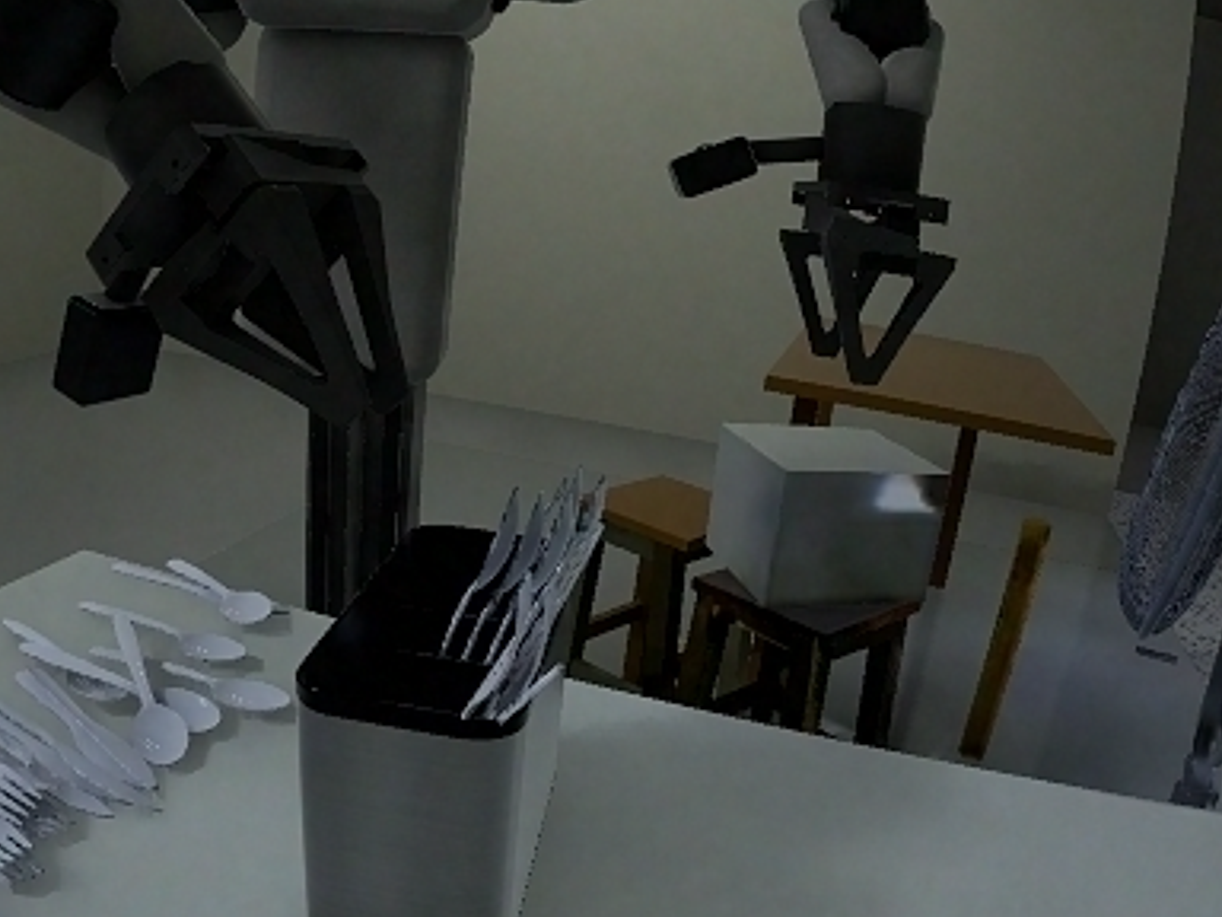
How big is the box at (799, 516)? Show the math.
Real span ≈ 37.9 cm
Endpoints: (710, 513), (941, 523)
Span in pixels = √((941 - 710)² + (523 - 513)²) = 231 px
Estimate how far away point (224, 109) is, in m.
0.331
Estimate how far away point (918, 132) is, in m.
0.509
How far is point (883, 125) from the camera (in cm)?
50.3
